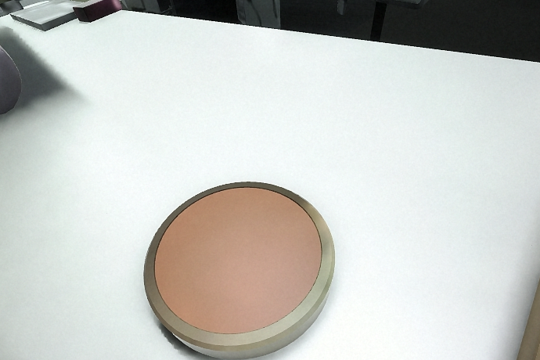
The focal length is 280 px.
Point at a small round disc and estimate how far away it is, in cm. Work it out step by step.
Position in the image: (278, 268)
Endpoints: (175, 335), (309, 201)
Apparent size = √((309 − 175)² + (335 − 201)²) = 190 px
Actual size ≈ 5.4 cm
Distance from the camera = focal length × actual size ÷ apparent size = 280 × 5.4 ÷ 190 = 8.0 cm
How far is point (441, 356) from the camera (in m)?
0.064
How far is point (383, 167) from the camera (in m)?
0.106
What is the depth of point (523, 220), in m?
0.083
